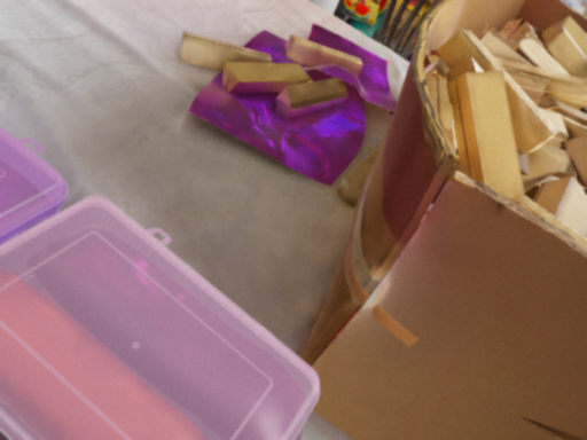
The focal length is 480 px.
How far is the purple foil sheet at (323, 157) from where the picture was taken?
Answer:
0.472 meters
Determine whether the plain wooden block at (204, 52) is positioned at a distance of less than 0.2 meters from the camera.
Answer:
No
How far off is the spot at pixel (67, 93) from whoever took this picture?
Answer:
0.396 meters
